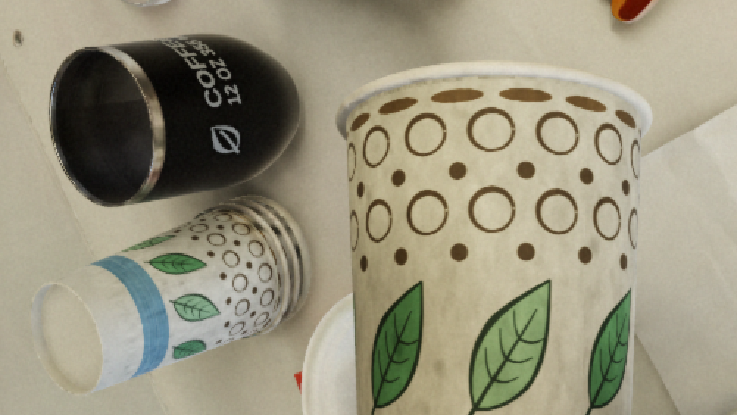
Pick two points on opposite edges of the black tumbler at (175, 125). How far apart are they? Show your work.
Actual size ≈ 8.1 cm
Edge pixels: (163, 38), (186, 194)
Size in pixels = √((186 - 163)² + (194 - 38)²) = 158 px
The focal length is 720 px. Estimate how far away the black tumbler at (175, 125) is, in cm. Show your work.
Distance from the camera = focal length × actual size / size in pixels = 720 × 8.1 / 158 = 36.9 cm
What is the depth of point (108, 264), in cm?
37.1
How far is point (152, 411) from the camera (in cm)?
54.1
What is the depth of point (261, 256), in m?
0.423
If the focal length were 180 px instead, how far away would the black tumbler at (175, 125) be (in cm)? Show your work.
Distance from the camera = focal length × actual size / size in pixels = 180 × 8.1 / 158 = 9.2 cm
